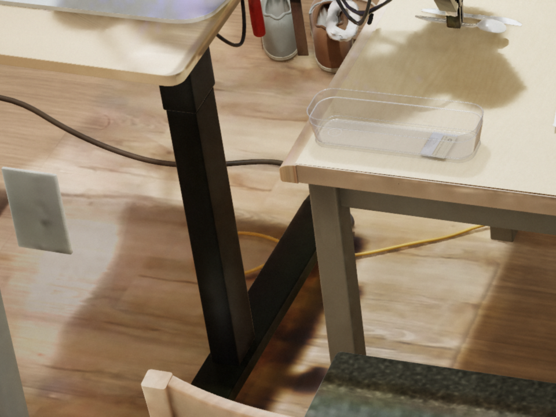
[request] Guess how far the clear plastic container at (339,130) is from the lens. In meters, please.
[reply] 3.49
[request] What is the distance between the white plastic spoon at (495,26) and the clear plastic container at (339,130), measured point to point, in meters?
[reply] 0.34
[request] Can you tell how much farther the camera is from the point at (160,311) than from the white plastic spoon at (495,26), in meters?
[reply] 0.81
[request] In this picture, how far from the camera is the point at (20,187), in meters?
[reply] 2.79
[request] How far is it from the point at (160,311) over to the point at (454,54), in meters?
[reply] 1.03
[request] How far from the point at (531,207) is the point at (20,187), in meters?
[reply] 0.88
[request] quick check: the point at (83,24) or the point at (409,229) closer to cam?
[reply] point at (83,24)
